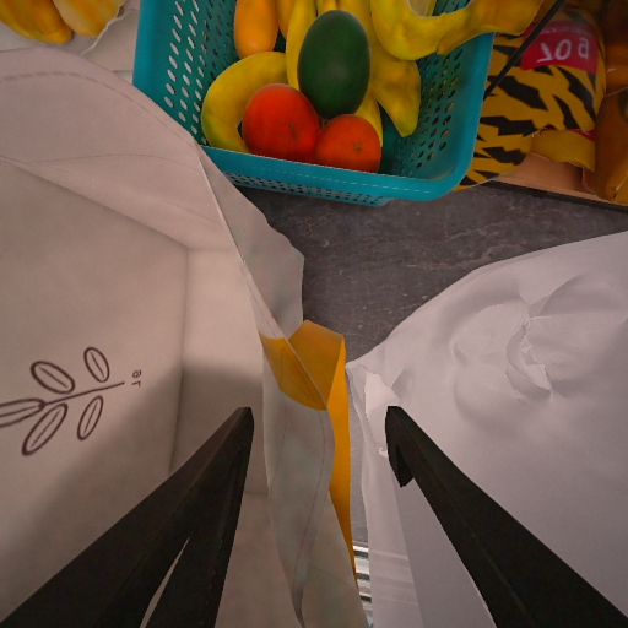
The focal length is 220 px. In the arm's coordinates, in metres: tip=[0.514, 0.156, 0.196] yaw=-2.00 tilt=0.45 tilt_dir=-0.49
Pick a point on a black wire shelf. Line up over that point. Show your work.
Black wire shelf: at (543, 172)
Spot straight below the gripper: (314, 345)
Offset right in the picture ≈ 0.271 m
Offset up in the picture ≈ 0.204 m
Picture right, in the arm's axes = (cos(yaw), sin(yaw)) = (cos(-2.00), sin(-2.00)) = (-0.416, -0.909)
Picture up, in the arm's axes = (-sin(yaw), cos(yaw)) = (0.909, -0.416)
Move = offset right · picture right + offset up · picture up = 0.271 · (-0.416, -0.909) + 0.204 · (0.909, -0.416) = (0.073, -0.331) m
New position = tip + move = (0.514, 0.156) + (0.073, -0.331) = (0.587, -0.175) m
Length of the move = √(0.073² + (-0.331)²) = 0.339 m
Lined up before the move (within 0.02 m)? 0.339 ≥ 0.02, so no
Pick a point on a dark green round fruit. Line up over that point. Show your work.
Dark green round fruit: at (333, 87)
Spot straight below the gripper: (314, 345)
Offset right in the picture ≈ 0.018 m
Offset up in the picture ≈ 0.237 m
Picture right, in the arm's axes = (cos(yaw), sin(yaw)) = (cos(-2.00), sin(-2.00)) = (-0.416, -0.909)
Picture up, in the arm's axes = (-sin(yaw), cos(yaw)) = (0.909, -0.416)
Move = offset right · picture right + offset up · picture up = 0.018 · (-0.416, -0.909) + 0.237 · (0.909, -0.416) = (0.208, -0.115) m
New position = tip + move = (0.514, 0.156) + (0.208, -0.115) = (0.722, 0.041) m
Length of the move = √(0.208² + (-0.115)²) = 0.238 m
Lined up before the move (within 0.02 m)? 0.238 ≥ 0.02, so no
